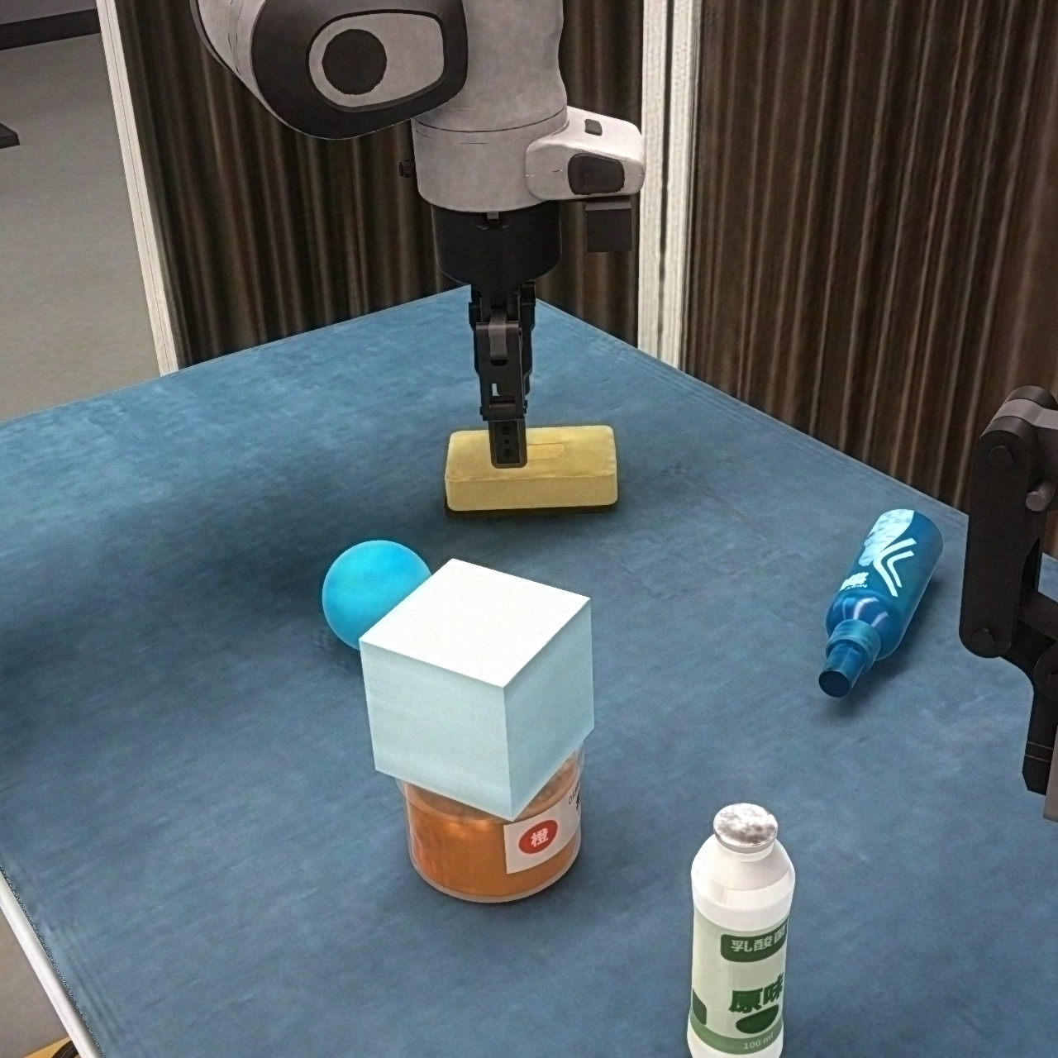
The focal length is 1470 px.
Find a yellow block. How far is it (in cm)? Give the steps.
Location: (586, 477)
Opposite edges: (444, 475), (616, 468)
Size in the image = √((616 − 444)² + (475 − 468)²) = 172 px
Actual size ≈ 10.9 cm
Depth = focal length × actual size ÷ size in the image = 1470 × 10.9 ÷ 172 = 93.2 cm
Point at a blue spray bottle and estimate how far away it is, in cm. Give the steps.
Location: (911, 550)
Opposite edges: (847, 572), (916, 607)
Size in the image = √((916 − 847)² + (607 − 572)²) = 77 px
Actual size ≈ 4.1 cm
Depth = focal length × actual size ÷ size in the image = 1470 × 4.1 ÷ 77 = 78.3 cm
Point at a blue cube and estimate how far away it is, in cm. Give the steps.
Location: (473, 707)
Opposite edges: (444, 795), (507, 574)
Size in the image = √((507 − 444)² + (795 − 574)²) = 230 px
Actual size ≈ 9.7 cm
Depth = focal length × actual size ÷ size in the image = 1470 × 9.7 ÷ 230 = 62.0 cm
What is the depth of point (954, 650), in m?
0.80
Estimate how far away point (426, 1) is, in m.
0.73
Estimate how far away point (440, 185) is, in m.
0.82
